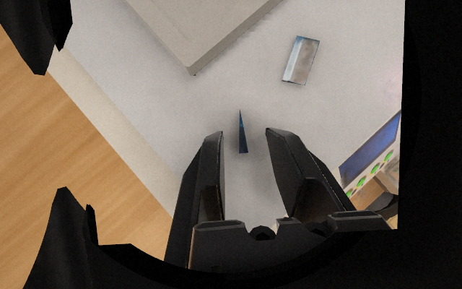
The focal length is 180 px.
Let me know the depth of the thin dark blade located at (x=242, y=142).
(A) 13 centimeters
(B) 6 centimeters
A
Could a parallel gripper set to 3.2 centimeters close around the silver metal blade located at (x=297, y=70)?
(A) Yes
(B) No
A
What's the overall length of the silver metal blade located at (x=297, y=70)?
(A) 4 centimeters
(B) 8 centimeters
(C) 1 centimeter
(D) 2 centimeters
A
